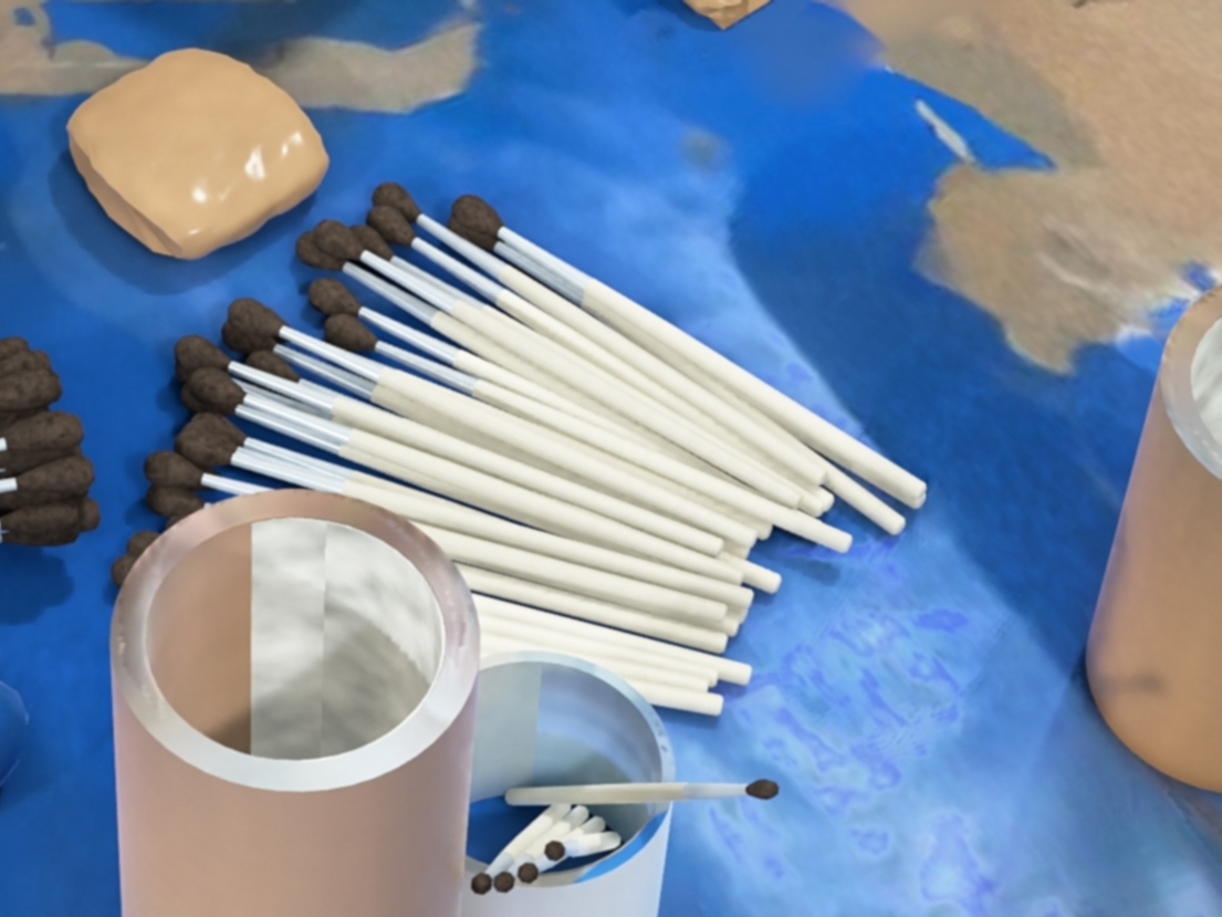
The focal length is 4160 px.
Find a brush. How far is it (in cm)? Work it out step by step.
Pixel: (185, 348)
Endpoints: (174, 346), (723, 540)
Span in pixels = sqrt((723 - 174)^2 + (540 - 346)^2) = 582 px
True span: about 19.4 cm
Depth = focal length * true span / span in pixels = 4160 * 19.4 / 582 = 138.7 cm
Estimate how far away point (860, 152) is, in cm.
147.6
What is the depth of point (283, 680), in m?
1.15
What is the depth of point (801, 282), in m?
1.44
